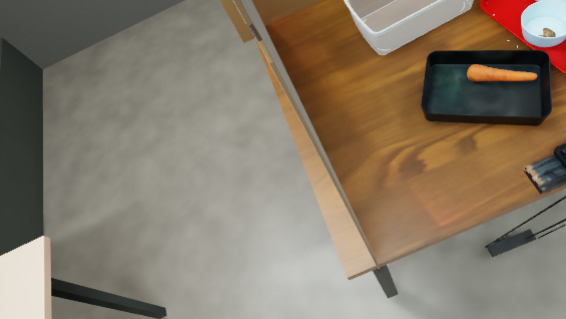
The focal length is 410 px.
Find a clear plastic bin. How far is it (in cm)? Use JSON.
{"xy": [401, 8], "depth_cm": 114.4}
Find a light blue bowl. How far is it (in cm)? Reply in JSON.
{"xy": [562, 26], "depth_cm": 98.6}
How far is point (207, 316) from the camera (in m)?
1.672
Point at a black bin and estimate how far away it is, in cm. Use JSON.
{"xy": [444, 77], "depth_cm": 100.7}
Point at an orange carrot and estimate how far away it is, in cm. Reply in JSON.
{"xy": [486, 72], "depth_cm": 94.6}
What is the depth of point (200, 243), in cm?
183.5
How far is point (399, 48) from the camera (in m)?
1.088
